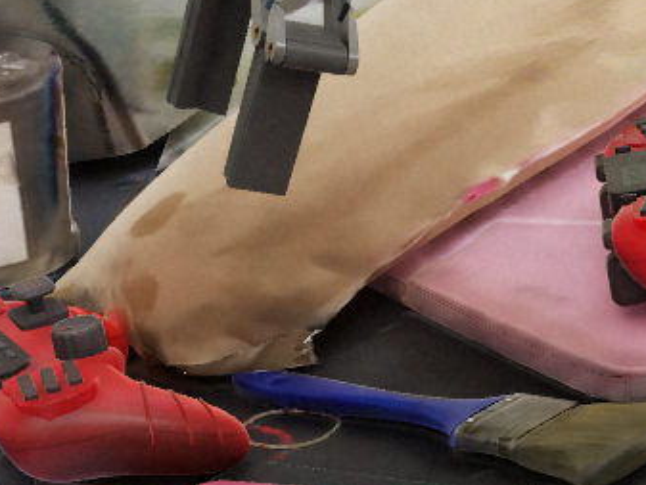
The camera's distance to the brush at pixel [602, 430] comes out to 1.62 meters.
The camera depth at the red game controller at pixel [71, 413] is 1.62 meters.
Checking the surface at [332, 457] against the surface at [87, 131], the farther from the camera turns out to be the surface at [87, 131].
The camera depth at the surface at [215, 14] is 1.64 meters.
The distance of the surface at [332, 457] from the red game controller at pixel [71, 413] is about 0.11 meters.
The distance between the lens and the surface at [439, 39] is 1.97 meters.
